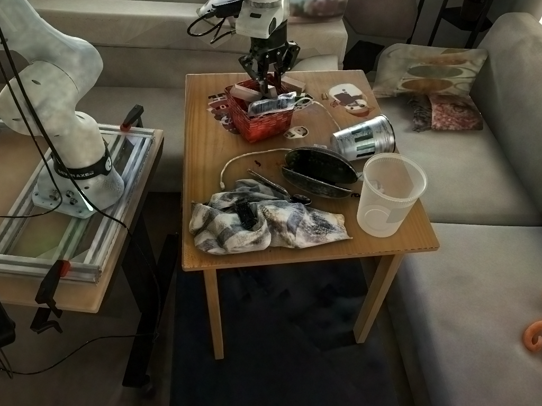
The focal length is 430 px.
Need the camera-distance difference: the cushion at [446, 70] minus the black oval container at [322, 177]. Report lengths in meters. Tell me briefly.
About 0.95 m.
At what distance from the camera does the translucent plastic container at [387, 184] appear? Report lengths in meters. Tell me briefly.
Estimated at 0.86 m.
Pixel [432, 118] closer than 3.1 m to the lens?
Yep
